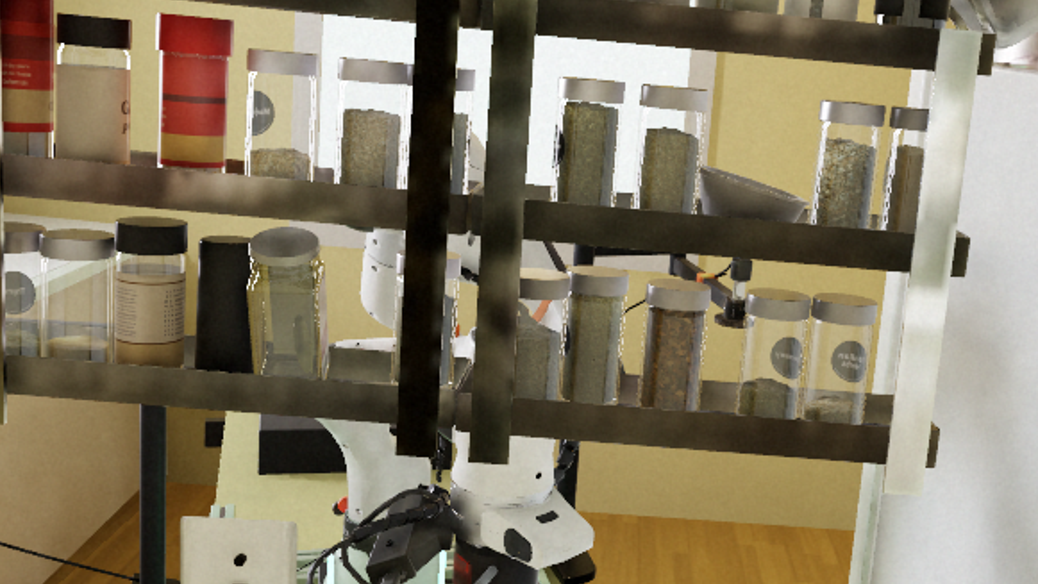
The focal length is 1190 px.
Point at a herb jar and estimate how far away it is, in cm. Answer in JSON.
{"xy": [379, 165], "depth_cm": 72.8}
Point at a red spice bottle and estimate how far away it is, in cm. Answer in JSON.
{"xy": [199, 47], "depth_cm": 72.3}
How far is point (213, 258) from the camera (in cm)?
74.9
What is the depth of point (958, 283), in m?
1.228
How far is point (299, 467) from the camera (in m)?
2.247
